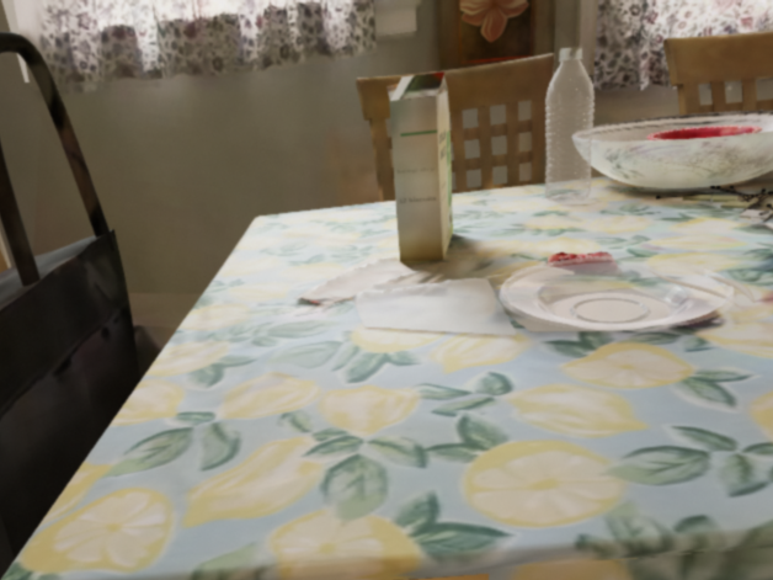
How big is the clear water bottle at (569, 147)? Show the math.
Physical span ≈ 18.0 cm
Edge pixels: (569, 60), (569, 199)
Span in pixels = 199 - 60 = 139 px
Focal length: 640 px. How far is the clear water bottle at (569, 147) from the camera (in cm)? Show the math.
Depth = focal length * physical span / span in pixels = 640 * 18.0 / 139 = 82.9 cm
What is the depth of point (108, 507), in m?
0.35
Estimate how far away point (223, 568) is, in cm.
29.5
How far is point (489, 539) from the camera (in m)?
0.29
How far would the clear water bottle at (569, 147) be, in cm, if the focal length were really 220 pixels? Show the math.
Depth = focal length * physical span / span in pixels = 220 * 18.0 / 139 = 28.5 cm
